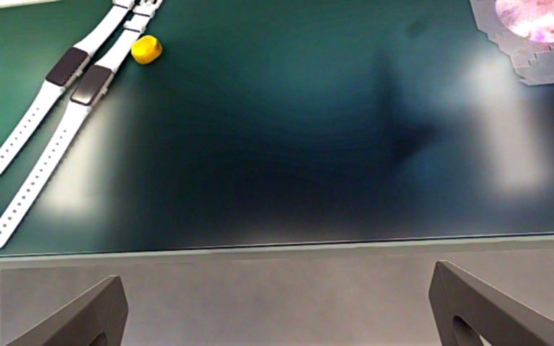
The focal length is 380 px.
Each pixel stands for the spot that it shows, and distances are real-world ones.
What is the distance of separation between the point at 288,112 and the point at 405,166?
10.1 centimetres

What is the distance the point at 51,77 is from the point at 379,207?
0.31 m

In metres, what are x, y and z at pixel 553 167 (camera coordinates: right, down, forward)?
(0.193, -0.004, 0.267)

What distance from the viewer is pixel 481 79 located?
0.30 metres

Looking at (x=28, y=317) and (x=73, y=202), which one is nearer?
(x=73, y=202)

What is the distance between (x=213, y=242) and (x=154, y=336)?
2.938ft

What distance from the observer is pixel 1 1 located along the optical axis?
1.350 feet

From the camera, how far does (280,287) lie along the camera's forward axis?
3.401 feet

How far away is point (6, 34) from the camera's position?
0.40 metres

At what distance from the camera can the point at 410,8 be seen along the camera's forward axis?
338 mm

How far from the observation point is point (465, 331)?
0.322ft

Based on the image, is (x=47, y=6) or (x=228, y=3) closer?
(x=228, y=3)

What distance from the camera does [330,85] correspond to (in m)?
0.32

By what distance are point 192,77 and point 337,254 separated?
197mm

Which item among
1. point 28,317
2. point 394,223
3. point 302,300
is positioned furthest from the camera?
point 28,317

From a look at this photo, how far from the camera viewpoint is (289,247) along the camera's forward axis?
27.1 cm

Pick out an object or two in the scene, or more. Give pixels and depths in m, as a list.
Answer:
- watch [16,210]: 0.308 m

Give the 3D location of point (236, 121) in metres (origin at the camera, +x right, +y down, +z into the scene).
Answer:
(-0.033, -0.043, 0.316)
